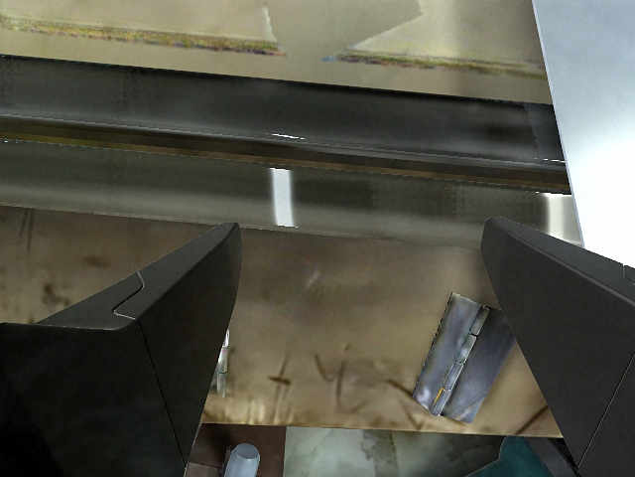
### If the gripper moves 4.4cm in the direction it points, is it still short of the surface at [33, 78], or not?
Yes.

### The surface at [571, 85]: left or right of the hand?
right

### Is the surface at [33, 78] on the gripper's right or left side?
left

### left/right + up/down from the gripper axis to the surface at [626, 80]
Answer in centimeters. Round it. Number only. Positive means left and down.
[-9, -3]

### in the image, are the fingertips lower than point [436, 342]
No.

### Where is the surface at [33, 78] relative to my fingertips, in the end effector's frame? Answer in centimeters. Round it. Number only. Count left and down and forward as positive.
[11, -3, 6]

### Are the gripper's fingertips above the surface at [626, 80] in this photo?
No.

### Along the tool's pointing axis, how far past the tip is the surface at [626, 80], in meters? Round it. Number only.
0.05

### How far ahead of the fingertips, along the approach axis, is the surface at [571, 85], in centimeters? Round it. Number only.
5

